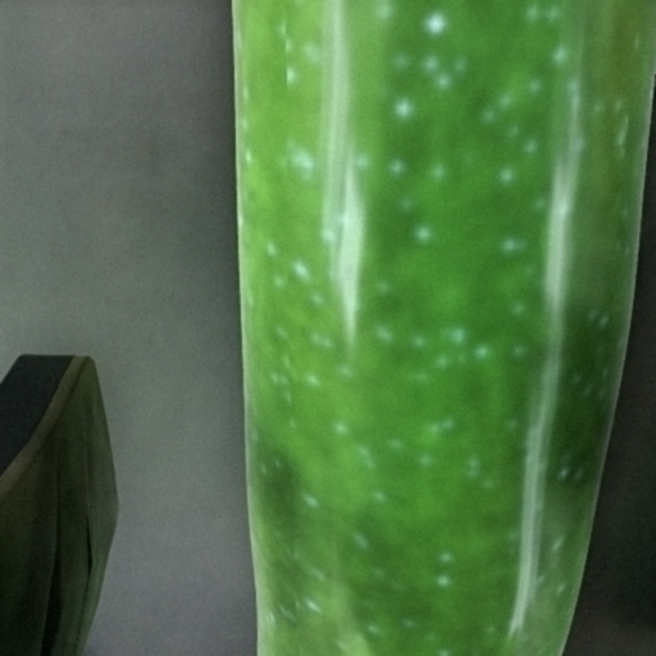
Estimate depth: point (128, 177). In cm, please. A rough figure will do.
10 centimetres

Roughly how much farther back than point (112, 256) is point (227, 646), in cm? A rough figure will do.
3 centimetres

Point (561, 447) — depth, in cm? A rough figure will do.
7 centimetres

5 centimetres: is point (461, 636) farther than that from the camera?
yes

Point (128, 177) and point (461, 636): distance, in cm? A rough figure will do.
7 centimetres

